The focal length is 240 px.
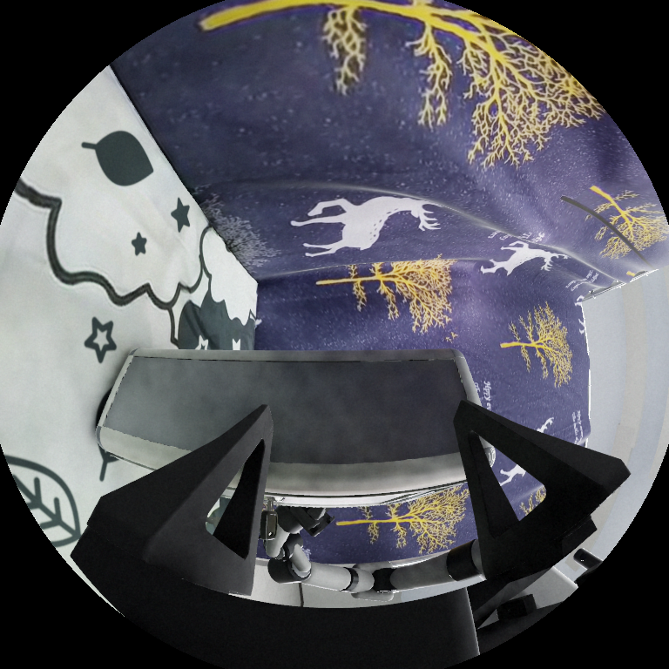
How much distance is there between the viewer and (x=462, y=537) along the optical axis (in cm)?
45.3

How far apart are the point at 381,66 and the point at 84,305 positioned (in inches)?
11.21

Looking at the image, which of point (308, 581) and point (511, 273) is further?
point (511, 273)

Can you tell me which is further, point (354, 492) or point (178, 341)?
point (178, 341)

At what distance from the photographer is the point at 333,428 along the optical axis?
12.6 cm

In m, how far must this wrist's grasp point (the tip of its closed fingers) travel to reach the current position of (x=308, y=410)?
0.04

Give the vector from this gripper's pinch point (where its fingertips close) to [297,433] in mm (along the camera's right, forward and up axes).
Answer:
(-35, 24, -19)

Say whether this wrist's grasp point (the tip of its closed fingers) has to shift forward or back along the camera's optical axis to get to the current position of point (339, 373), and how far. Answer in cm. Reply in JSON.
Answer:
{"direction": "forward", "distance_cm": 5.1}

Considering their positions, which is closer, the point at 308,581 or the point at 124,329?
the point at 124,329

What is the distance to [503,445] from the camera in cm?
6.2

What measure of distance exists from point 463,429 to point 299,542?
410 millimetres

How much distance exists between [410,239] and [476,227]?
13.2 cm

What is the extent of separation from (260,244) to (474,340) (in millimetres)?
564

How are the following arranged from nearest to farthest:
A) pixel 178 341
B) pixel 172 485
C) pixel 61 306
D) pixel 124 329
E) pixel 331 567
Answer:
pixel 172 485 < pixel 61 306 < pixel 124 329 < pixel 178 341 < pixel 331 567

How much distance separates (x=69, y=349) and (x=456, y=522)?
0.82m

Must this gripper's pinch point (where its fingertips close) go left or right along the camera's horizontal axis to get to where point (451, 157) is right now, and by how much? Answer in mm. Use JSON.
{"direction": "right", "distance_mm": 105}

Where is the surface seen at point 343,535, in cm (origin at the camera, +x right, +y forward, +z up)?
(2.3, 46.6, -50.8)

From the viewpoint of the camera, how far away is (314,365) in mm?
154

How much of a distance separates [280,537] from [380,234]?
0.54 m

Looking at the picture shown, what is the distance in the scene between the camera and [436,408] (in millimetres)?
132

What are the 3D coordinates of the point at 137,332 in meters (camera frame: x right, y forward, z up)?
(-0.187, 0.177, 0.002)

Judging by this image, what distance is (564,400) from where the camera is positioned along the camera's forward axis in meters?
0.54

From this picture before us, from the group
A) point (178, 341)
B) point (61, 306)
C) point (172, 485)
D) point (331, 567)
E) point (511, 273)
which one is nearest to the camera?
point (172, 485)

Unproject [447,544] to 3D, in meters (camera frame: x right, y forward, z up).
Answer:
(0.319, 0.448, -0.594)

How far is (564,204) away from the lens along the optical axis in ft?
0.76

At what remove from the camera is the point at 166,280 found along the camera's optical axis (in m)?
0.22

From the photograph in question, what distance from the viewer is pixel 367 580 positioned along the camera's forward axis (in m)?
0.34
